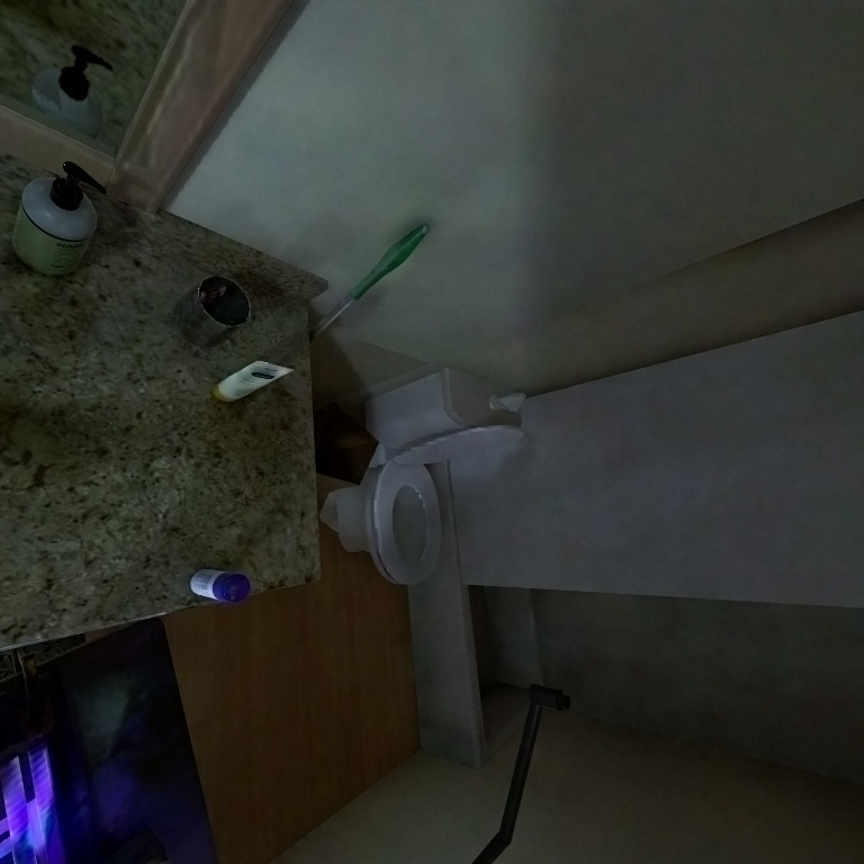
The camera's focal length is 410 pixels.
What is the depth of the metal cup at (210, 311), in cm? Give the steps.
Physical size ≈ 12.0 cm
Edge pixels: (183, 339), (238, 284)
Apparent size = √((238 - 183)² + (339 - 284)²) = 78 px
Distance from the camera = focal length × physical size / apparent size = 410 × 12.0 / 78 = 63.1 cm
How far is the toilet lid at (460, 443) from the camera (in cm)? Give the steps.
Physical size ≈ 49.4 cm
Edge pixels: (394, 460), (522, 428)
Apparent size = √((522 - 394)² + (460 - 428)²) = 132 px
Distance from the camera = focal length × physical size / apparent size = 410 × 49.4 / 132 = 153.4 cm
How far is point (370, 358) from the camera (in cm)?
124.5
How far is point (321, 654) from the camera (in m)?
1.68
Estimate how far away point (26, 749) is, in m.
0.49
